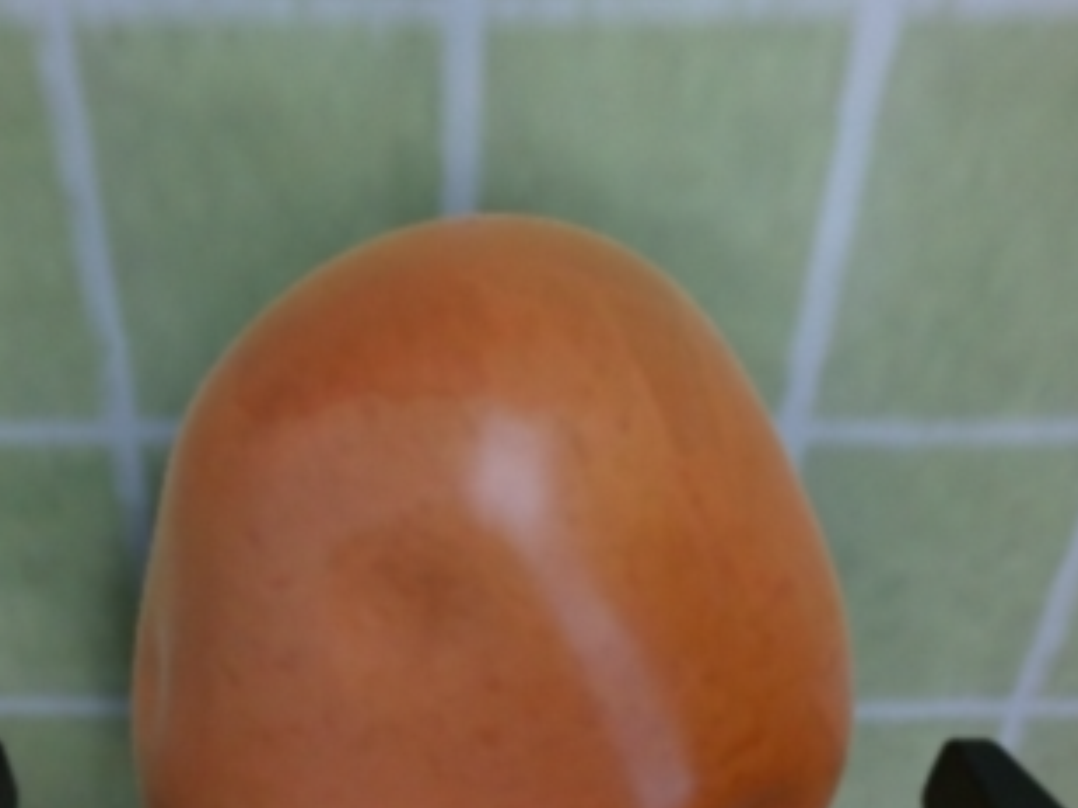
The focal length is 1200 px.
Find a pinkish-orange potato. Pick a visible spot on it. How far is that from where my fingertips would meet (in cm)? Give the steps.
Where the fingertips would meet: pixel (470, 768), depth ≈ 11.4 cm
Pinkish-orange potato: pixel (558, 662), depth ≈ 8.7 cm
Ahead = object depth − fingertip depth = 8.7 − 11.4 = -2.7 cm
Right of the fingertips ≈ 0.5 cm
Down from the fingertips ≈ -1.5 cm
Straight-line distance = √(ahead² + right² + down²) = √((-2.7)² + 0.5² + (-1.5)²) = 3.1 cm
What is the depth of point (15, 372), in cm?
13.7
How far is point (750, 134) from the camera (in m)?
0.120
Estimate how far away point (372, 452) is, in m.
0.087
